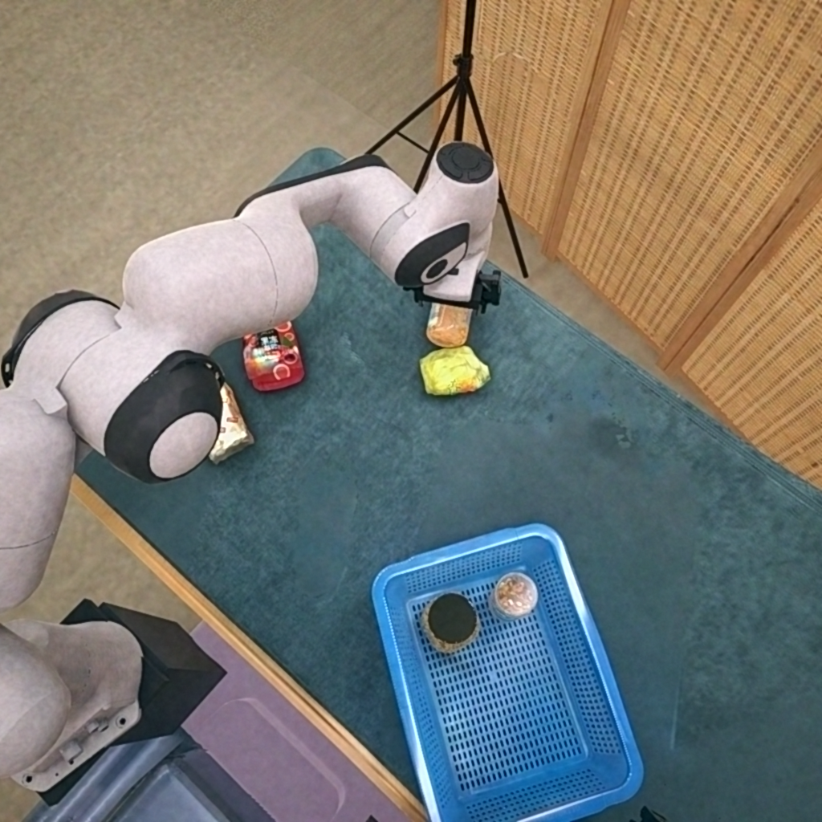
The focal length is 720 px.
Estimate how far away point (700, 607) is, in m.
1.047
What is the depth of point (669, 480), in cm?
111.5
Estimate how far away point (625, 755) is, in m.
0.886
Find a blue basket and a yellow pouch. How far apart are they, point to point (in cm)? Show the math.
Blue basket: at (609, 766), depth ≈ 92.4 cm
Yellow pouch: at (453, 375), depth ≈ 113.2 cm
Offset in the image plane ≈ 54.6 cm
Depth offset = 113.2 - 92.4 = 20.8 cm
Total distance = √(offset in the image plane² + depth offset²) = √(54.6² + 20.8²) = 58.4 cm
